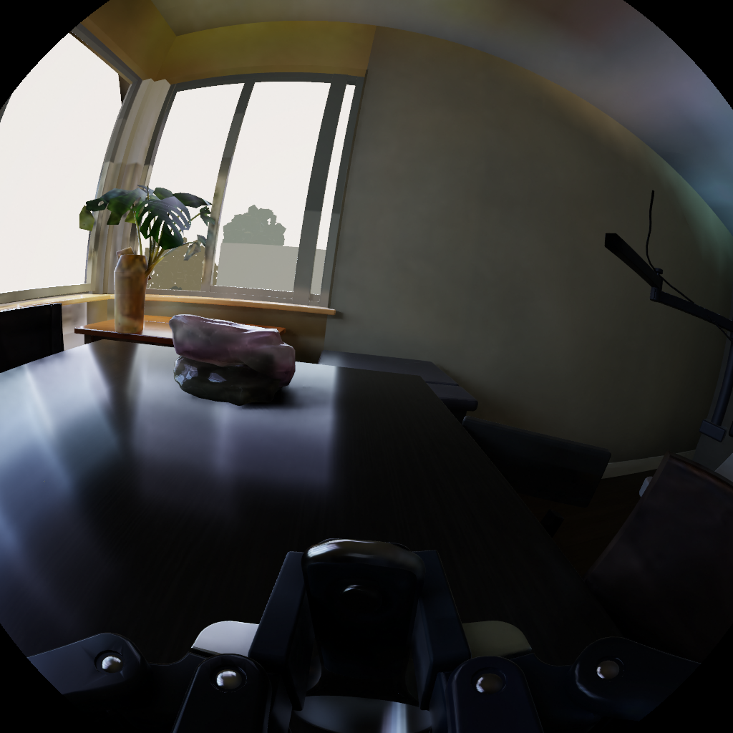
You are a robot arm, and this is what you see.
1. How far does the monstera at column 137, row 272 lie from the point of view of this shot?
738 millimeters.
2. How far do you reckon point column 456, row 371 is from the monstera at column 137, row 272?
1320 millimeters.
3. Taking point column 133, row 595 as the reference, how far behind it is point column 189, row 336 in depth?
287 millimeters.
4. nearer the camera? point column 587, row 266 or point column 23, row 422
Point column 23, row 422.
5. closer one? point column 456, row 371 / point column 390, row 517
Point column 390, row 517.
